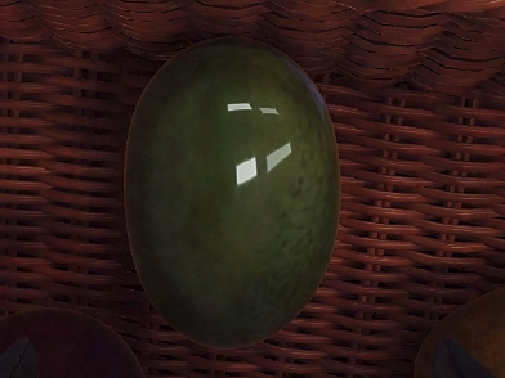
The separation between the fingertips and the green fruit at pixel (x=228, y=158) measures 1.9 inches.
